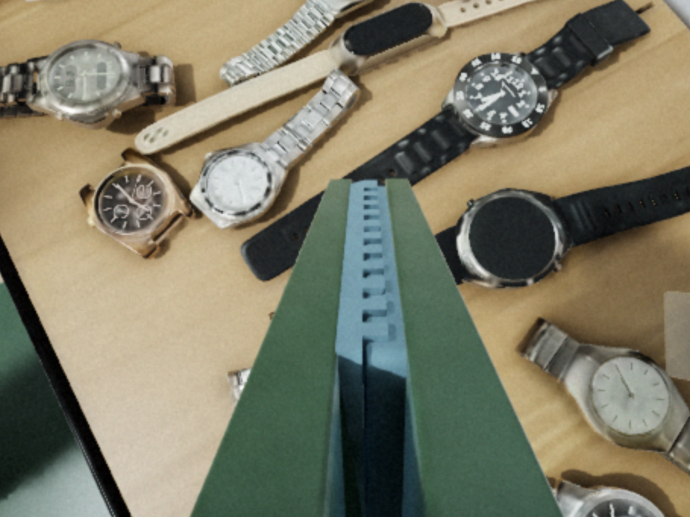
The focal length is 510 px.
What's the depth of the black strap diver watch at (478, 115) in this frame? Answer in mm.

That's 242 mm.

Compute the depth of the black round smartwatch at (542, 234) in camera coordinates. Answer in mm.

Approximately 224 mm.

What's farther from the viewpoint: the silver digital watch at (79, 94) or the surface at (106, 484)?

The surface at (106, 484) is the more distant one.

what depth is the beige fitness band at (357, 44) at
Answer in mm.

Roughly 256 mm.

